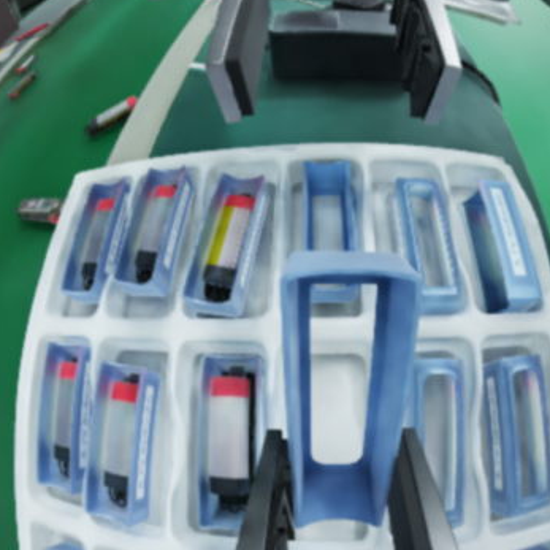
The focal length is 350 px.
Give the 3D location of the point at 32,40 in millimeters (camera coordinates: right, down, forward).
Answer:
(-546, -507, 509)

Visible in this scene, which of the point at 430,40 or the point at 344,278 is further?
the point at 344,278

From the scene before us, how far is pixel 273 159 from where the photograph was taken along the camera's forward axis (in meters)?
0.205

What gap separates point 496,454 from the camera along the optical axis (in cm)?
12.4

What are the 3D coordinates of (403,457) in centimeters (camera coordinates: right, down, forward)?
(3.0, 4.4, 7.1)

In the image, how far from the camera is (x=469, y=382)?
140 mm

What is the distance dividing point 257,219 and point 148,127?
160 mm

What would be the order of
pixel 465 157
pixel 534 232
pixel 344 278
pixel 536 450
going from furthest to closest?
pixel 465 157 → pixel 534 232 → pixel 536 450 → pixel 344 278

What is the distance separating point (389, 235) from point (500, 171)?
0.295 ft

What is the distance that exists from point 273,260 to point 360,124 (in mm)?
137

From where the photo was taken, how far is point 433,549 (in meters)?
0.046

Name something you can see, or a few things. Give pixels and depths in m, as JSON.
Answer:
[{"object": "blue housing", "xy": [392, 381], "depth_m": 0.077}, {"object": "empty housing", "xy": [498, 465], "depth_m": 0.121}]

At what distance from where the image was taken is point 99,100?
35.3cm

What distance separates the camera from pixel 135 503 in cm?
13.1

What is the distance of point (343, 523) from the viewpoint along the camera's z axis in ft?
0.433

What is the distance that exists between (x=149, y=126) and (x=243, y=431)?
0.829 feet

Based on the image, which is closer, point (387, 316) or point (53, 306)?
point (387, 316)

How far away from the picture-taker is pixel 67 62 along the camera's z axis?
1.447 feet
